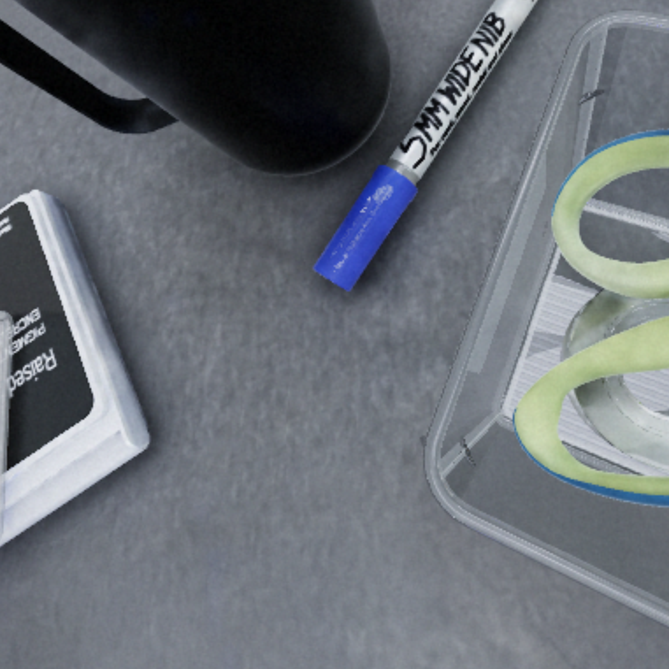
What's the distance between the spot at pixel (x=132, y=420) and the marker at (x=439, y=111)? I need it in metres. Format: JSON -> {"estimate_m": 0.159}
How far back from the lens is the marker at (x=439, y=111)? I need it in metres. Format: JSON -> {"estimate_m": 0.148}
How much extra distance from the camera does the spot at pixel (x=50, y=647) have compared with the spot at pixel (x=113, y=21)? I need it in metres. Format: JSON -> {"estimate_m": 0.110}
Which sits closer to the camera, the spot at pixel (x=129, y=587) or the spot at pixel (x=360, y=223), in this frame? Format: JSON -> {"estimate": "spot at pixel (x=360, y=223)"}
Which is farther away in this picture, the spot at pixel (x=417, y=244) or the spot at pixel (x=132, y=420)? Format: JSON -> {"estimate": "spot at pixel (x=132, y=420)"}
